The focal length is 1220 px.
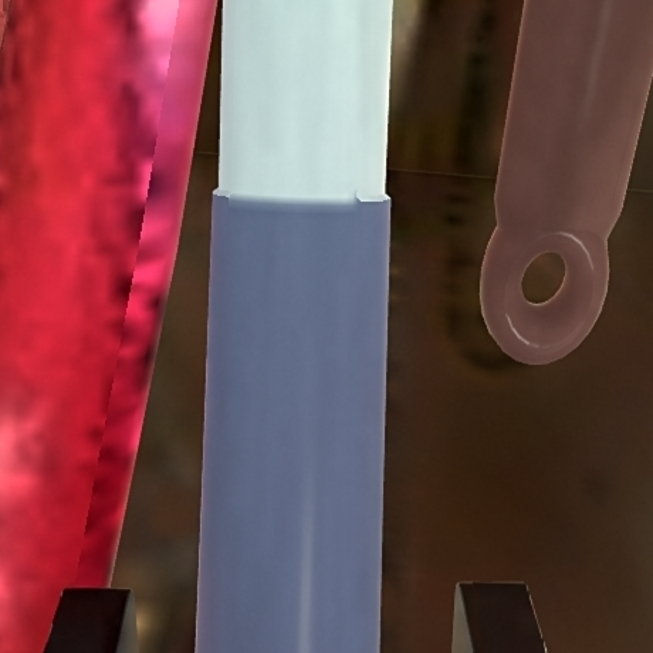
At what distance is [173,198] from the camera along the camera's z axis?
123 millimetres

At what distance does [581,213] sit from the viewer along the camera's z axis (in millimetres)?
192

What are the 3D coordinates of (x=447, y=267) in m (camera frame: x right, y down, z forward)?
(0.031, -0.015, 0.315)

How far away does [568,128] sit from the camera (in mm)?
186

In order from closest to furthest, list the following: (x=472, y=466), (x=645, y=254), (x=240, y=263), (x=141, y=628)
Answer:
(x=240, y=263), (x=141, y=628), (x=472, y=466), (x=645, y=254)

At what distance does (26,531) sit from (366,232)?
46 millimetres

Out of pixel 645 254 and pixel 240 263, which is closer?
pixel 240 263

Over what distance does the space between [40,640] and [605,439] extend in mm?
146

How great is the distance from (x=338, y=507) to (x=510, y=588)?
0.059ft

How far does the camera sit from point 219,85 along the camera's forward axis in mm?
374

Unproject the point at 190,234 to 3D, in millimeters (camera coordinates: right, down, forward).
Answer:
(-36, -24, 323)

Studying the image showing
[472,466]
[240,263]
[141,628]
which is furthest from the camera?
[472,466]

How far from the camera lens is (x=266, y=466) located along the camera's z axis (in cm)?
11.7

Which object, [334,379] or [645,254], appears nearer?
[334,379]

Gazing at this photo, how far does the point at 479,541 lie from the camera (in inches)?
8.24

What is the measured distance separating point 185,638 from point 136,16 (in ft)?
0.330

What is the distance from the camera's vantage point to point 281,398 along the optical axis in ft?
0.377

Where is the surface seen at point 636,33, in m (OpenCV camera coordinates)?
(0.045, -0.043, 0.181)

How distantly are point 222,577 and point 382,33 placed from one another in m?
0.055

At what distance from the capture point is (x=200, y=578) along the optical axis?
0.408 feet

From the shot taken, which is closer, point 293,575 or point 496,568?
point 293,575

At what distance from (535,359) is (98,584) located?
9.9 cm

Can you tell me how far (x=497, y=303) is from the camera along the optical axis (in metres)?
0.199
